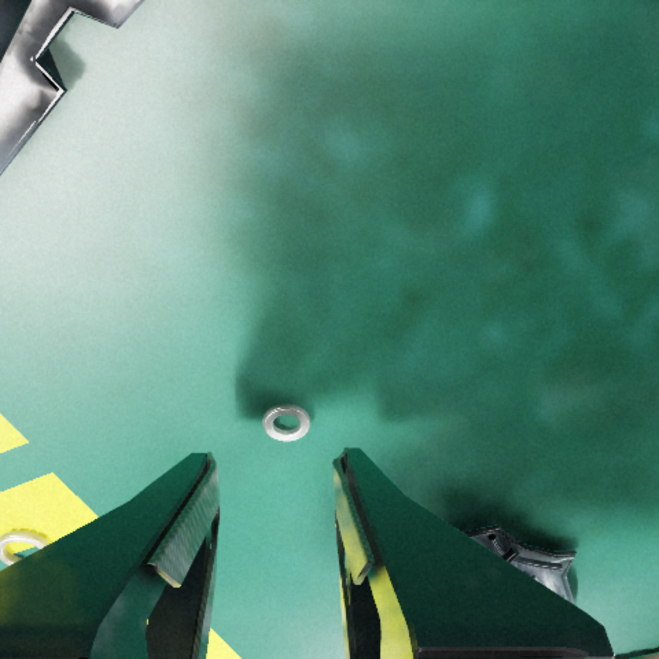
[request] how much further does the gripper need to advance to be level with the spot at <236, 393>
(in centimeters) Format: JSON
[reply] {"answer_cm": 2}
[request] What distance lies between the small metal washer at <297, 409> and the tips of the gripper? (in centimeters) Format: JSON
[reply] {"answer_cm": 2}
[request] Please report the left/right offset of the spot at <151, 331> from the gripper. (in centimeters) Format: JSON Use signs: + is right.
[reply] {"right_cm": -3}
